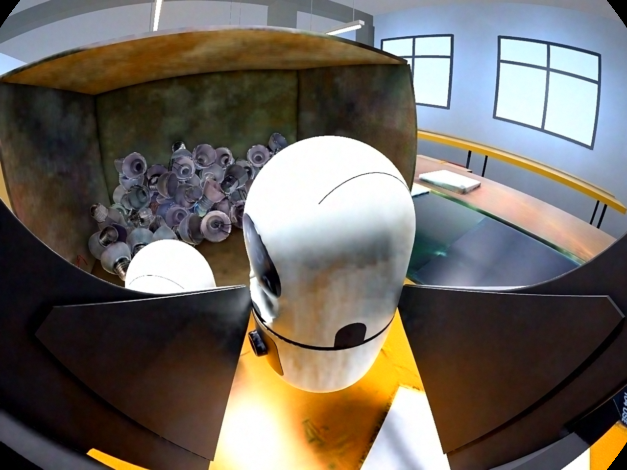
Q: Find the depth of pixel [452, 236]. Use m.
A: 0.450m
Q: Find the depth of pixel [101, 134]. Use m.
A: 0.354m
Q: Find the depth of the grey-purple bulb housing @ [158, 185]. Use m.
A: 0.372m
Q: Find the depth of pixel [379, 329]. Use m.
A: 0.094m
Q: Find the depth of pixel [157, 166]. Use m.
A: 0.416m
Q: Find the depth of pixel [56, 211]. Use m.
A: 0.203m
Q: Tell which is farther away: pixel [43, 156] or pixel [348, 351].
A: pixel [43, 156]
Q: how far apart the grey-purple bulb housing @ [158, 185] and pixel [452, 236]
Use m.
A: 0.537m
